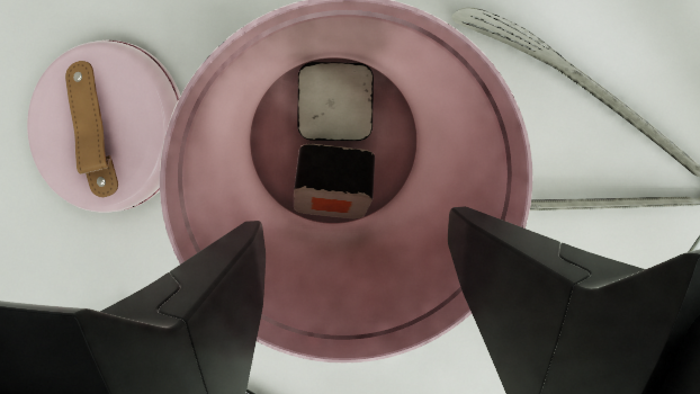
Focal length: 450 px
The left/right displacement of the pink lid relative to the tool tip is 15 cm left.
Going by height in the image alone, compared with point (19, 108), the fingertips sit lower.
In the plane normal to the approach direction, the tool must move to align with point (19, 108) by 22 cm left and 0 cm up.
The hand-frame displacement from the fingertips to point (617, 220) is 21 cm right, 8 cm down and 15 cm forward.
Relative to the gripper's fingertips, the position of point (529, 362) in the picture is lower.
